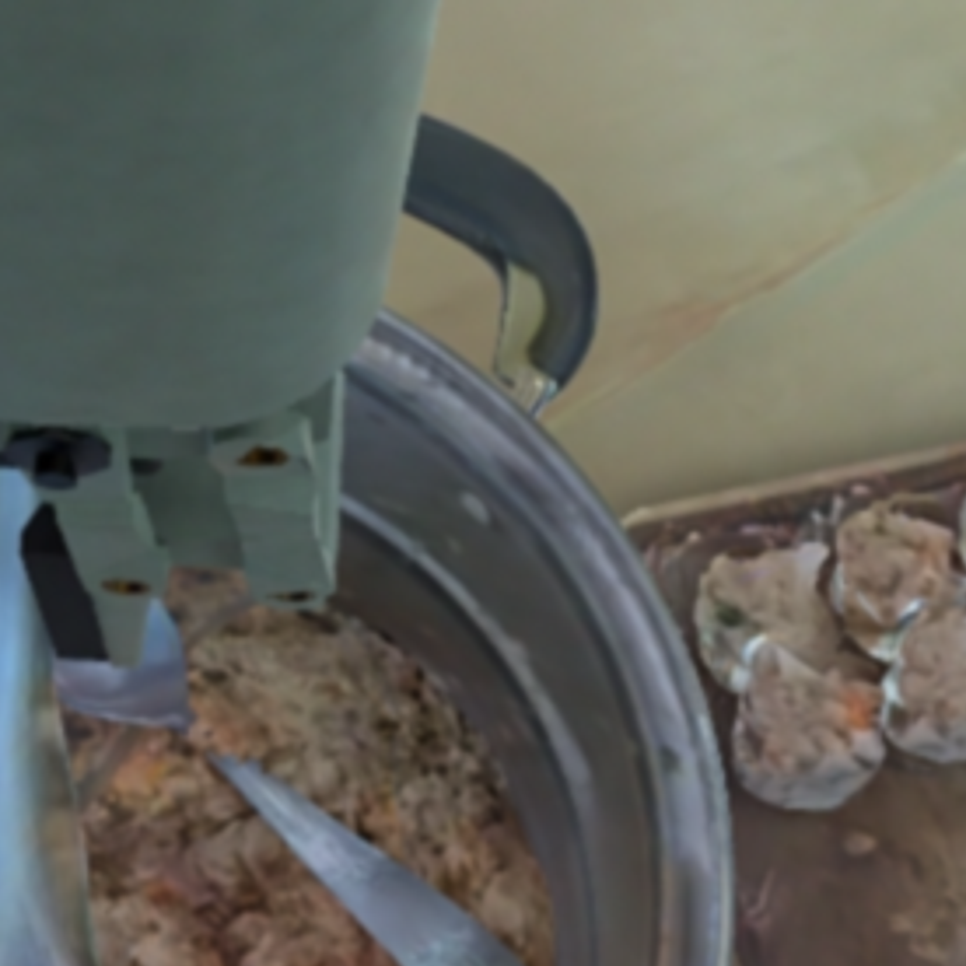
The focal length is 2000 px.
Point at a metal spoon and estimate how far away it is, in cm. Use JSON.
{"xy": [425, 943], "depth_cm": 45.4}
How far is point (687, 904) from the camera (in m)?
0.369
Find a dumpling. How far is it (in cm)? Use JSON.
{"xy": [817, 750], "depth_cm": 48.0}
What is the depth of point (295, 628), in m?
0.513
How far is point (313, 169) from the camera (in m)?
0.136
